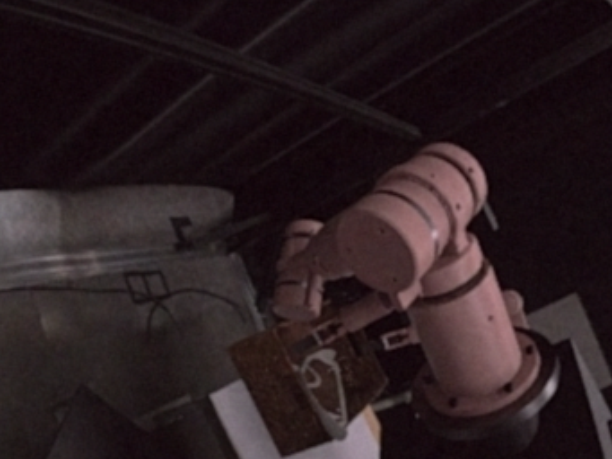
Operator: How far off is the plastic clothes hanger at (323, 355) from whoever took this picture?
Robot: The range from the camera to the plastic clothes hanger at (323, 355) is 4.4 feet.
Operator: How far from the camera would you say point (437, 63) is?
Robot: Point (437, 63) sits 7.2 feet from the camera.
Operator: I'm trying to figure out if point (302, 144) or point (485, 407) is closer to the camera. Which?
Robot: Of point (302, 144) and point (485, 407), the camera is closer to point (485, 407).
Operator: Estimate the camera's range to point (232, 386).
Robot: From the lens, point (232, 386) is about 3.5 feet away.
